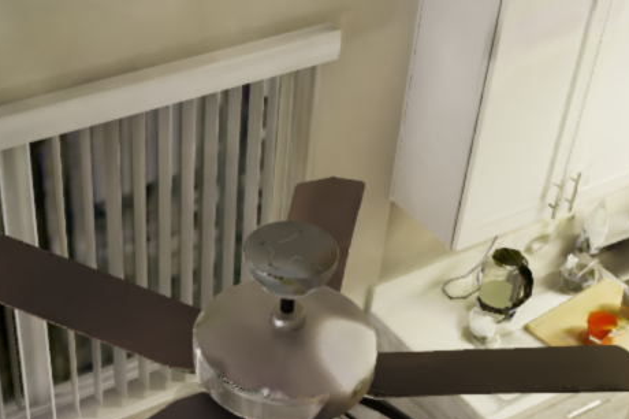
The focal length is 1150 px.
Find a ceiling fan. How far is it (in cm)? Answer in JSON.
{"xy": [324, 360], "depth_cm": 177.3}
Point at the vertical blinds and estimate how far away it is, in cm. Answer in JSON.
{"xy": [250, 58], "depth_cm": 297.7}
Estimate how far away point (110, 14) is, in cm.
273.2
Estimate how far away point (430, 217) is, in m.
3.566
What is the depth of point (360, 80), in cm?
332.4
